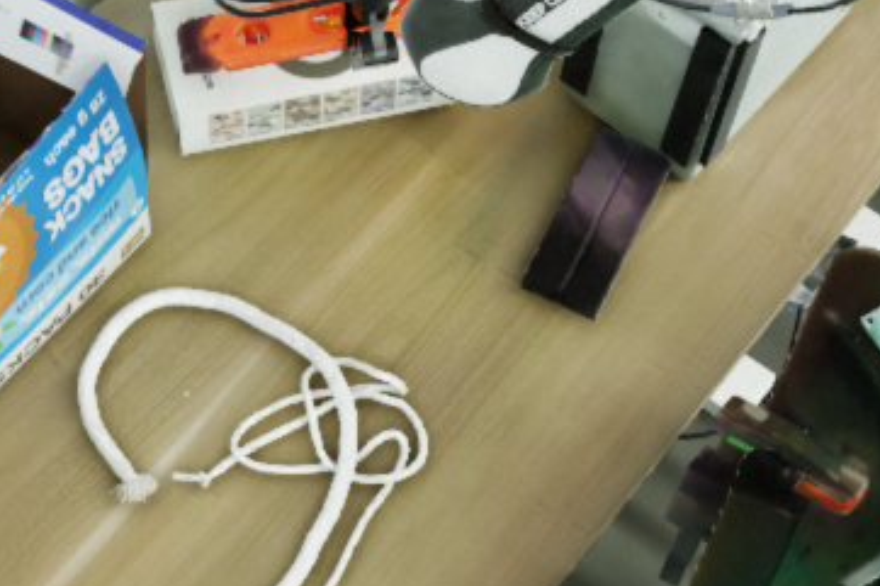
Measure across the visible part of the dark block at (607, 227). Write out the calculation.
Actual size ≈ 6.6 cm
Endpoints: (559, 204), (634, 241)
Size in the image = √((634 − 559)² + (241 − 204)²) = 84 px
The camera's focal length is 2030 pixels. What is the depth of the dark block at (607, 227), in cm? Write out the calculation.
Depth = focal length × actual size / size in the image = 2030 × 6.6 / 84 = 159.5 cm
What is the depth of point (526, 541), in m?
1.513
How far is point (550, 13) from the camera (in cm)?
119.4
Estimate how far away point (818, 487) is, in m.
1.303
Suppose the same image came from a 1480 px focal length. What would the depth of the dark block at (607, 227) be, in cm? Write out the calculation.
Depth = focal length × actual size / size in the image = 1480 × 6.6 / 84 = 116.3 cm
